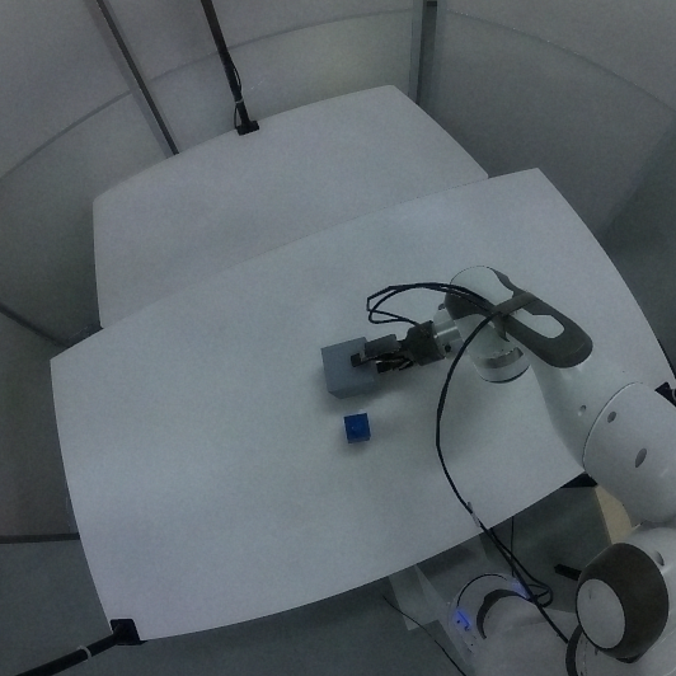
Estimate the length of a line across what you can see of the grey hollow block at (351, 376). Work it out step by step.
Real span ≈ 11.3 cm
Edge pixels: (343, 342), (356, 396)
Apparent span = √((356 - 343)² + (396 - 342)²) = 56 px
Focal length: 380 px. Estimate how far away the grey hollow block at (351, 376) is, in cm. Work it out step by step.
Distance = focal length × real span / apparent span = 380 × 11.3 / 56 = 76.7 cm
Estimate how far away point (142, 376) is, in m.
0.864
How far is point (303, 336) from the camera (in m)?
0.831
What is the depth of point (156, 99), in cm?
88.9
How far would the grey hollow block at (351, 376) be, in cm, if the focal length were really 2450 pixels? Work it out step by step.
Distance = focal length × real span / apparent span = 2450 × 11.3 / 56 = 494.4 cm
